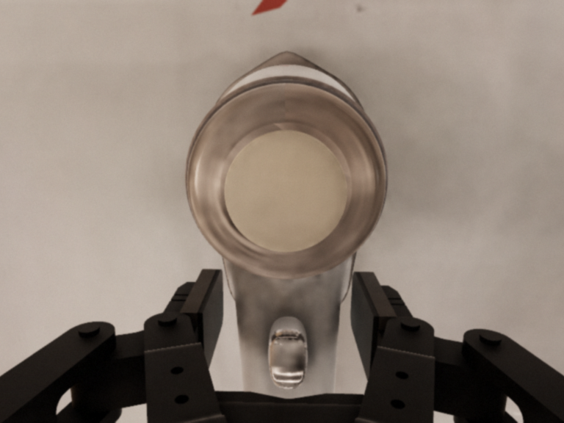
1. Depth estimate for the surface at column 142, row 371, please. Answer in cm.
Its depth is about 10.9 cm.
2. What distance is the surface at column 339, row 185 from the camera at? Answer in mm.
Depth: 104 mm.
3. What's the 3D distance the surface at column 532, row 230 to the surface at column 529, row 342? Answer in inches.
I get 2.9 in.
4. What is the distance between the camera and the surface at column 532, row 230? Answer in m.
Its depth is about 0.257 m.
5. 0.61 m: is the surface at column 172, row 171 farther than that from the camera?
No.
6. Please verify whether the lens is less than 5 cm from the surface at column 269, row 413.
No.
